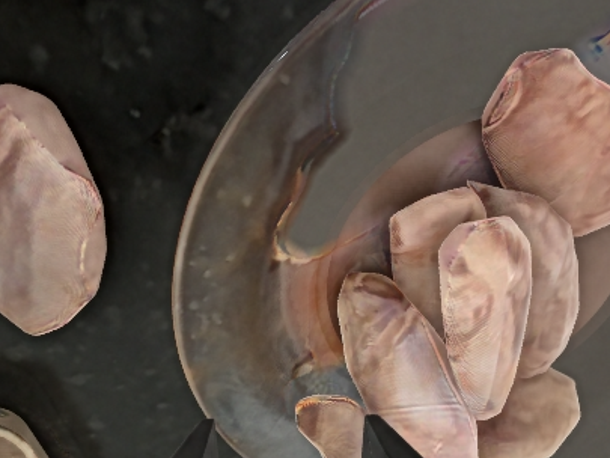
Depth to the raw pink chicken at column 576, row 158, please. Close to 6.2 in.
If you stretched a string from the raw pink chicken at column 576, row 158 straight to the raw chicken wing at column 12, row 175, how long would it be? Close to 6.8 in.
Is the raw chicken wing at column 12, row 175 out past 8 in from the camera? nope
Depth of pixel column 440, row 154 from the viewer? Maybe 6.5 in.
I want to know how far pixel column 577, row 283 is from the camera. 7.6 in.
What's the depth of pixel column 413, row 368 in this frame? Its depth is about 6.9 in.
Estimate the camera's range to pixel column 360, row 427. That's 7.1 in.
Camera distance of pixel column 567, row 291? It's roughly 7.3 in from the lens.
